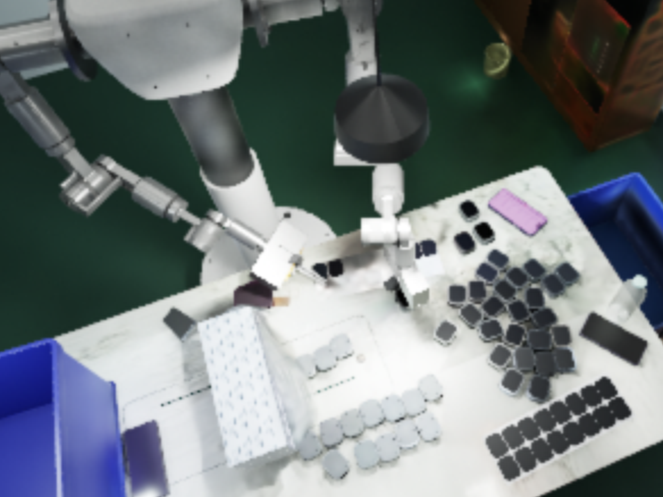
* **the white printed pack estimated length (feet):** 1.2
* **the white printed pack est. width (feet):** 0.7
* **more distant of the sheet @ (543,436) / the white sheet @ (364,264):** white sheet
